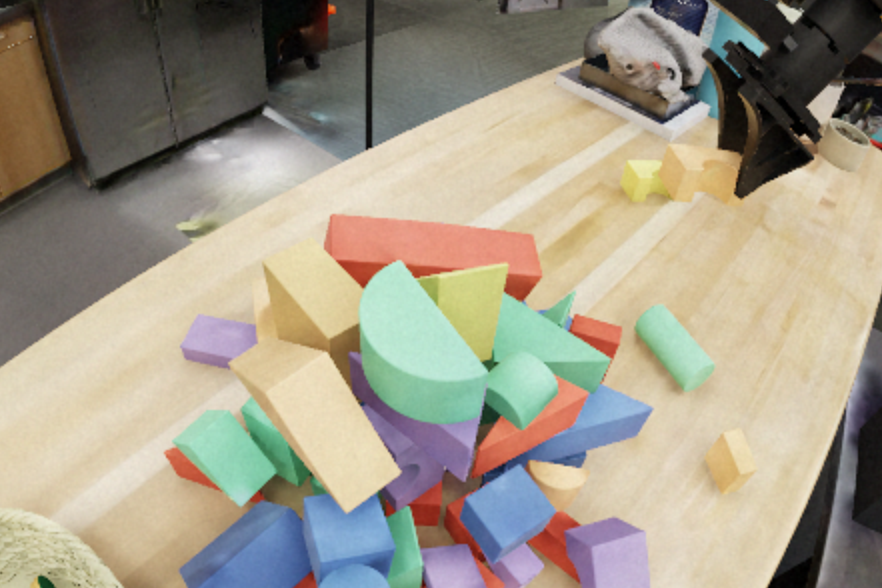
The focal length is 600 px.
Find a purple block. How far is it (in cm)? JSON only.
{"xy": [615, 545], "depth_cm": 31.5}
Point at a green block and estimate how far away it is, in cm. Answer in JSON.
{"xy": [397, 339], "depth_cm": 26.0}
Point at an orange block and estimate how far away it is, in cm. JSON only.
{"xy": [681, 159], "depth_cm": 46.4}
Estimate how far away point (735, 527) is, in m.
0.41
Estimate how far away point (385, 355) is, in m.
0.25
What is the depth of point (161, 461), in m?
0.40
